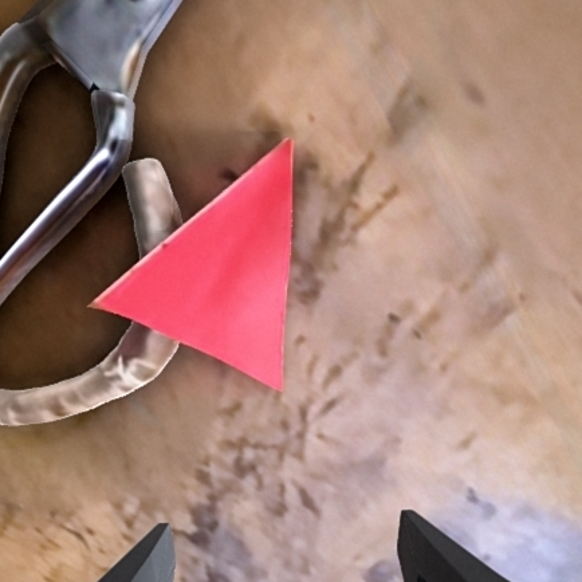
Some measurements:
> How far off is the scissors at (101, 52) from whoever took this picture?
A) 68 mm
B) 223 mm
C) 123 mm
C
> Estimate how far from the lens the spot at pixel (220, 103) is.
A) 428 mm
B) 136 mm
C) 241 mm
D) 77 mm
B
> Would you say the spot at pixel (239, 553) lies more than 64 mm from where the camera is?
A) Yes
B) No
A
